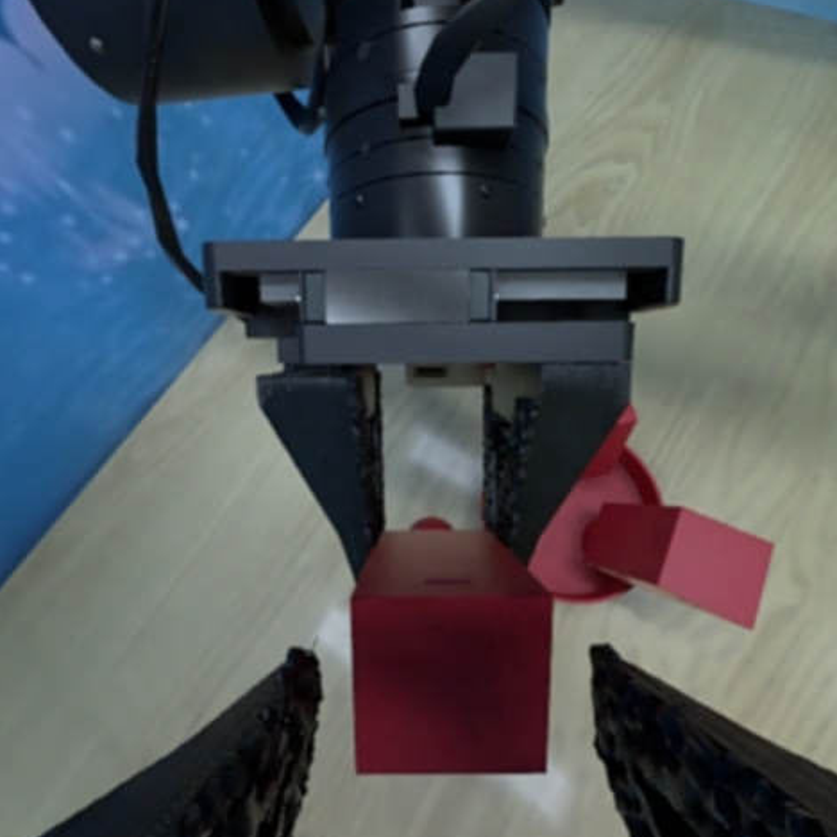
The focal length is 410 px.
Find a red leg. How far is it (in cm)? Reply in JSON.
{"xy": [412, 632], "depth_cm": 7.1}
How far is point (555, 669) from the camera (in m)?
0.239
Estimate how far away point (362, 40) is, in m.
0.086
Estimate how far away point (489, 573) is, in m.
0.083
